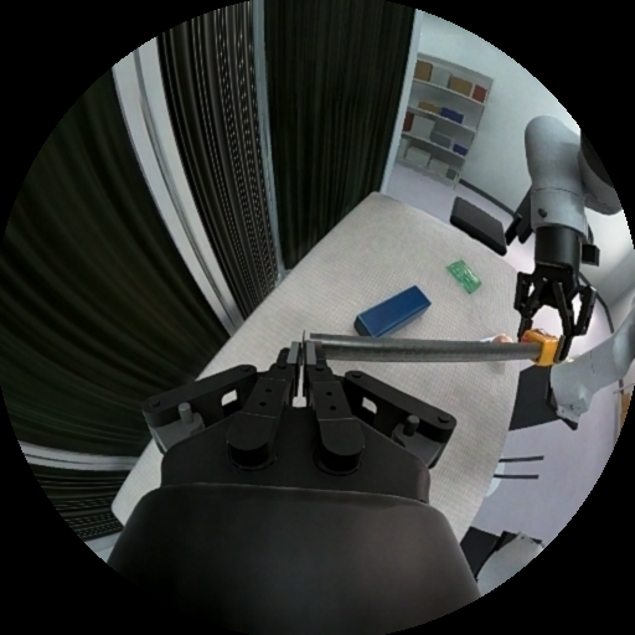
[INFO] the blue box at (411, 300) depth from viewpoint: 0.404 meters
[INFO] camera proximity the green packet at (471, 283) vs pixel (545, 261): Pixel (545, 261)
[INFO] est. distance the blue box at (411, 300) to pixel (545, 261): 0.261 meters
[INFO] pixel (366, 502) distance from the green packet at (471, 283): 0.626 meters
